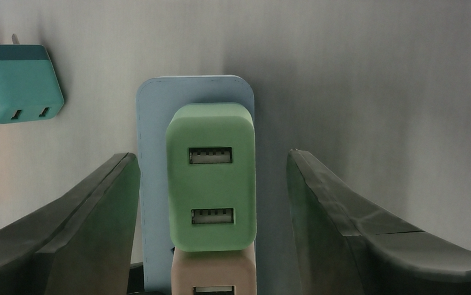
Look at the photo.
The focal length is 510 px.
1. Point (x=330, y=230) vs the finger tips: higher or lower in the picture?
lower
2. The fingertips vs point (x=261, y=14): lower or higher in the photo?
lower
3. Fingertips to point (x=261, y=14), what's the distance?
0.085 metres
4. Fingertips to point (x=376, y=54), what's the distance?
0.069 metres
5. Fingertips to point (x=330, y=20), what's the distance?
0.074 metres
